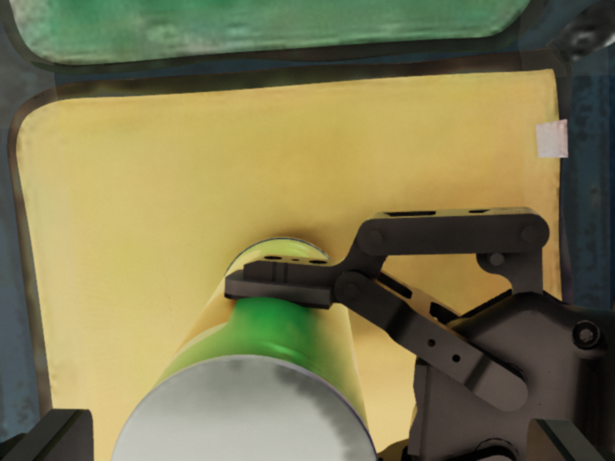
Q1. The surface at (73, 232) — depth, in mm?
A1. 399 mm

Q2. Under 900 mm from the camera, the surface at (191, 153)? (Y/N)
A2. Y

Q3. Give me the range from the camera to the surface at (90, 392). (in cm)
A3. 41.2 cm

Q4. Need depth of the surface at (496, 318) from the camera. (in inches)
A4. 9.1 in

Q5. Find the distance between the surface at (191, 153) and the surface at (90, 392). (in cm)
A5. 14.7 cm

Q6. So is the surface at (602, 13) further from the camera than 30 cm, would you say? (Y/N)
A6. Y

